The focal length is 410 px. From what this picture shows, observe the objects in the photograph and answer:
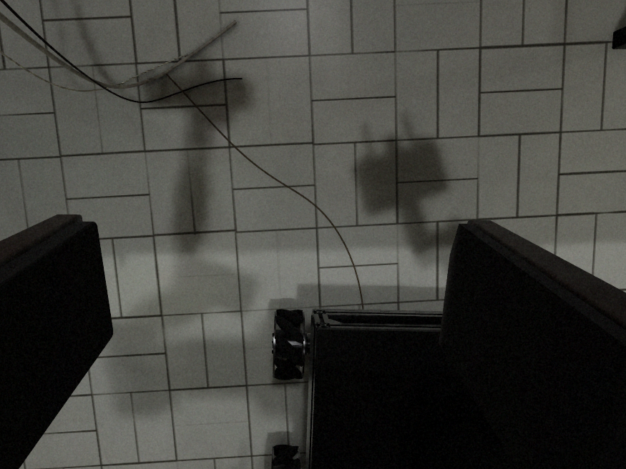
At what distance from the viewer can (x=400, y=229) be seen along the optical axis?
1024mm

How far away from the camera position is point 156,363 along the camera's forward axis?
3.344 feet

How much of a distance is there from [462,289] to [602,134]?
3.948 ft

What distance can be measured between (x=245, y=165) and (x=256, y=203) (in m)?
0.094

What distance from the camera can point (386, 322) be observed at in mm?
882

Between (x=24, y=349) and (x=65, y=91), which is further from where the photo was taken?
(x=65, y=91)

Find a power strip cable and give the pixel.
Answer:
[35,44]

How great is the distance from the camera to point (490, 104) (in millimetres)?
1003

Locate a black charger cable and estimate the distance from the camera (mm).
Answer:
(16, 14), 475 mm

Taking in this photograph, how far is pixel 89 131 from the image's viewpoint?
94.1cm

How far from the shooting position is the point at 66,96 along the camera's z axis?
0.927 meters

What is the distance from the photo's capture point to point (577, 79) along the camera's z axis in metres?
1.011

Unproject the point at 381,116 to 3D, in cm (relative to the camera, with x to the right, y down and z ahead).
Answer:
(16.2, -28.1, 98.7)

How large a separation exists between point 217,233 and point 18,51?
1.991 feet

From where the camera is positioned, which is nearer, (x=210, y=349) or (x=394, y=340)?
(x=394, y=340)

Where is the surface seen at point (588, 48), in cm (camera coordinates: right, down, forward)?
(64.6, -43.6, 100.5)

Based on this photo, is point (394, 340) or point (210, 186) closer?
point (394, 340)

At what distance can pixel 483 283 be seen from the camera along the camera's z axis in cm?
6.2

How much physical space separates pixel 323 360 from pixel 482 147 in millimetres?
643
